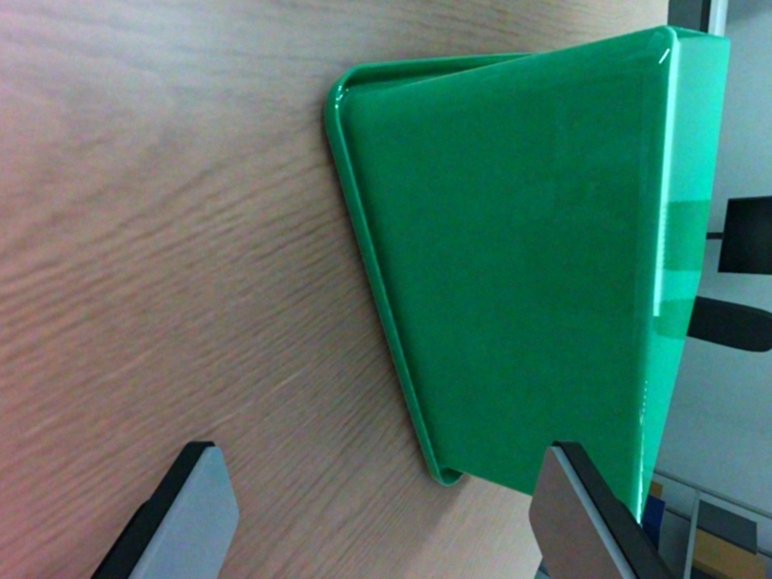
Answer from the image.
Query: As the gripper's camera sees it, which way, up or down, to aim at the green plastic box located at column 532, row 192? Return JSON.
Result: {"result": "up"}
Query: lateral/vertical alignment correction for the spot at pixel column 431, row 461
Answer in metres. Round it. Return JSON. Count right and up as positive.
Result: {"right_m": 0.03, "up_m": -0.13}
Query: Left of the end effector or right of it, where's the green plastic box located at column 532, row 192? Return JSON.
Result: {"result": "right"}
